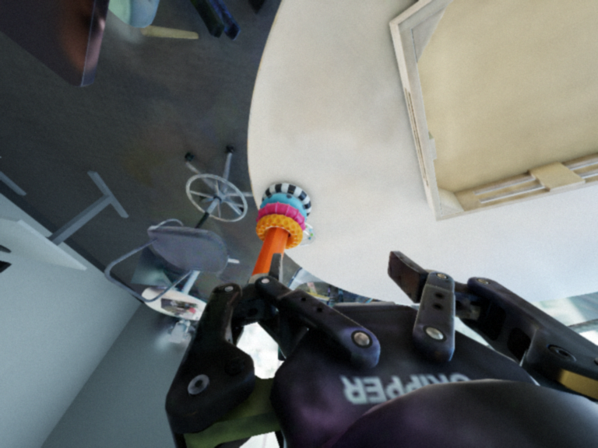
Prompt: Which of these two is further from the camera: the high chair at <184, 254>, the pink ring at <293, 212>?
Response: the high chair

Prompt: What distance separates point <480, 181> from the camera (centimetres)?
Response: 32.4 centimetres

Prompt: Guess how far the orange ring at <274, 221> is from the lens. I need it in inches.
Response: 13.0 inches

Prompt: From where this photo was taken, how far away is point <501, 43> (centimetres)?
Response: 21.0 centimetres

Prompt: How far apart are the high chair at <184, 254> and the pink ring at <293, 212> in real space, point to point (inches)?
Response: 51.8 inches

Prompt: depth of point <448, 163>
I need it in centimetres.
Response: 31.1 centimetres

